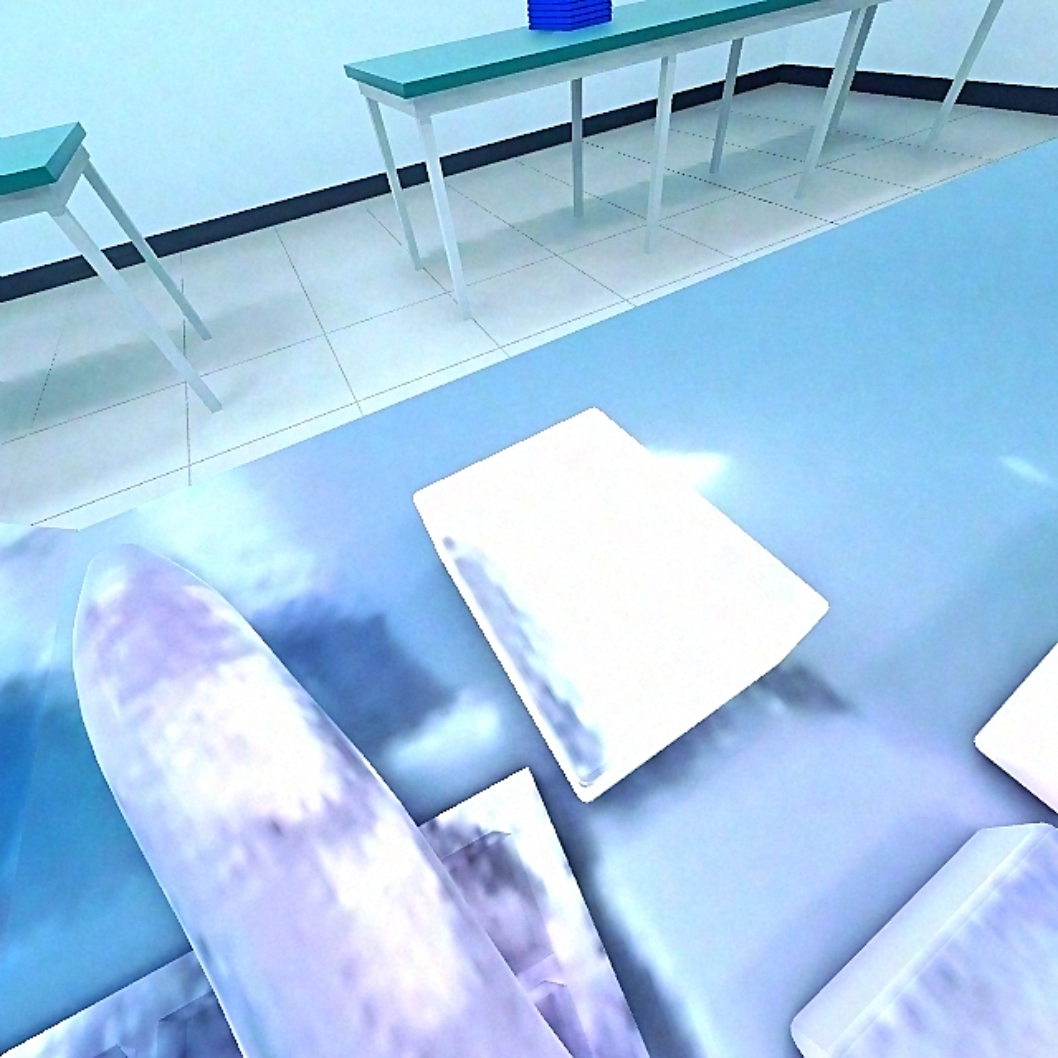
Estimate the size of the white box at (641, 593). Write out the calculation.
Actual span ~ 15.5 cm
Endpoints: (546, 429), (710, 713)
Span in the image = sqrt((710 - 546)**2 + (713 - 429)**2) = 328 px
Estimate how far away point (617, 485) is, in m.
0.217
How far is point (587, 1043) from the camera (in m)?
0.139
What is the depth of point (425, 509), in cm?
22.0
